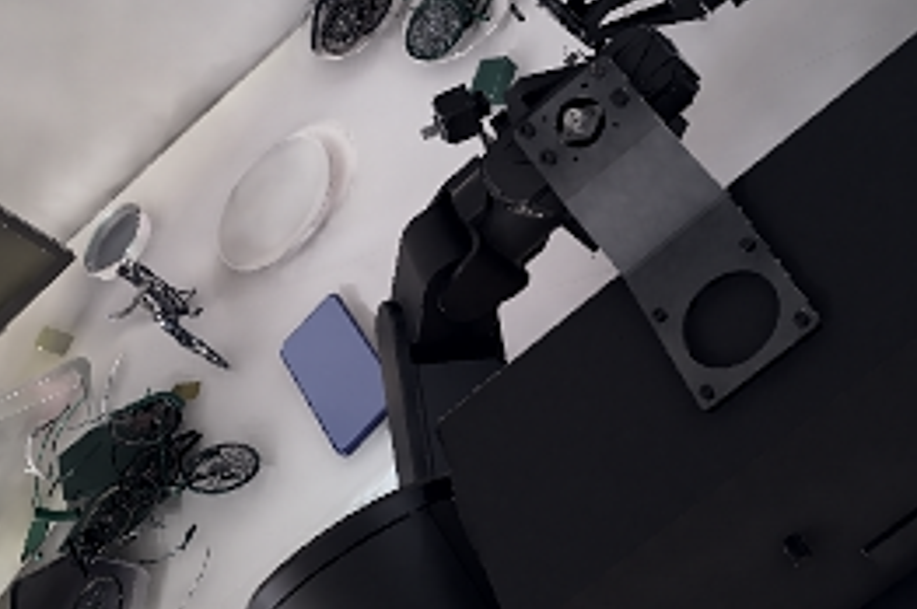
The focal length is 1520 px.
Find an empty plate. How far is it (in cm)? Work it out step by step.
Location: (264, 190)
Edges: (233, 265), (316, 140)
Size in the image = sqrt((316 - 233)**2 + (265 - 140)**2) = 150 px
Physical size ~ 14.3 cm
Depth = focal length * physical size / size in the image = 1520 * 14.3 / 150 = 144.9 cm
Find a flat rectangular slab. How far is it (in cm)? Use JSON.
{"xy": [341, 362], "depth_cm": 126.6}
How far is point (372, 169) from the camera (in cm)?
139.7
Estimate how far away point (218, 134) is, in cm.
160.4
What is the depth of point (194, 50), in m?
1.604
